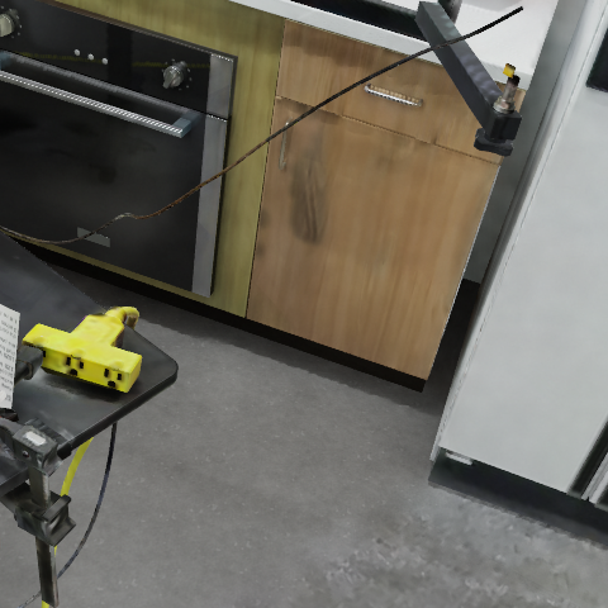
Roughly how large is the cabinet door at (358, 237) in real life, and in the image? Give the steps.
Physical span ≈ 44.8 cm
Edges: (261, 205), (462, 272)
Apparent span = √((462 − 261)² + (272 − 205)²) = 212 px
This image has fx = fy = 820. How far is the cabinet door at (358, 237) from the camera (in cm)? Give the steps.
Depth = focal length × physical span / apparent span = 820 × 44.8 / 212 = 173.3 cm
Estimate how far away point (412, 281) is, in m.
1.74
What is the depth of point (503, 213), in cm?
227.3
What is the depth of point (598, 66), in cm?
119.5
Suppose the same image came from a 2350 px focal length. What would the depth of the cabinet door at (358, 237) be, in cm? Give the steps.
Depth = focal length × physical span / apparent span = 2350 × 44.8 / 212 = 496.6 cm
